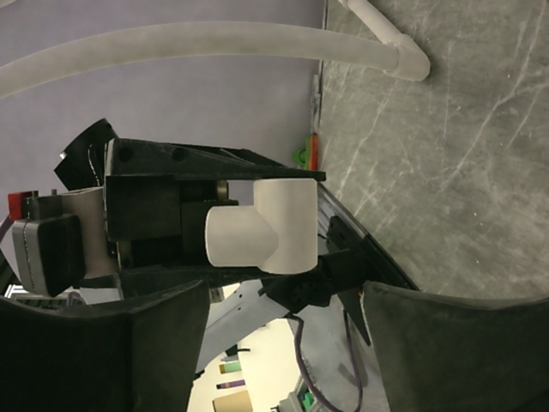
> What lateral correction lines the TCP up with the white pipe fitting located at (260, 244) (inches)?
Looks like 0.5in left.
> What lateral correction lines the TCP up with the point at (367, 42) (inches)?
Looks like 2.8in right.
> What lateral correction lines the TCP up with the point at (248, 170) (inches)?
Looks like 0.7in left.
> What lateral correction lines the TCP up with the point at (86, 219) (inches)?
Looks like 4.9in left.
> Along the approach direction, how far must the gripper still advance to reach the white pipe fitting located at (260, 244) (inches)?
Estimated 0.9in.
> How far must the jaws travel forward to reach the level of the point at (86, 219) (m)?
0.036m along the approach axis.
